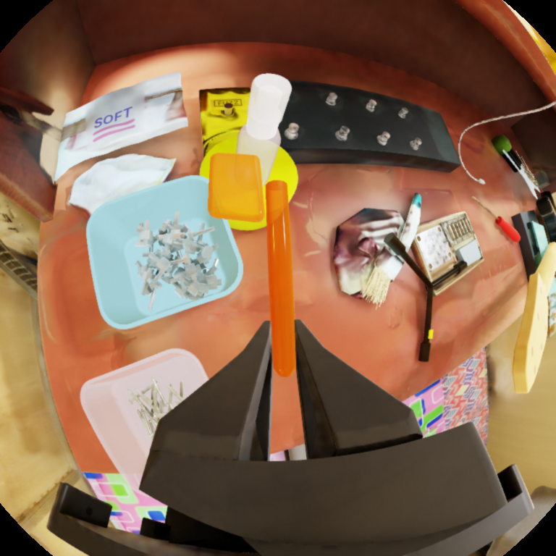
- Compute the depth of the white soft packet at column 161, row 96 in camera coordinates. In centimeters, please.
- 21.0 cm from the camera.
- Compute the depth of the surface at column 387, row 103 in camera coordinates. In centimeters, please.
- 27.3 cm from the camera.
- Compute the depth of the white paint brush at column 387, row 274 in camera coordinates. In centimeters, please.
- 24.2 cm from the camera.
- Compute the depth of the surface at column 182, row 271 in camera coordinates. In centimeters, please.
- 20.4 cm from the camera.
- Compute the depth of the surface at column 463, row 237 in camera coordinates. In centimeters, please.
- 29.7 cm from the camera.
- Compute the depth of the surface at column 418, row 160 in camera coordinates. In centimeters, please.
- 29.0 cm from the camera.
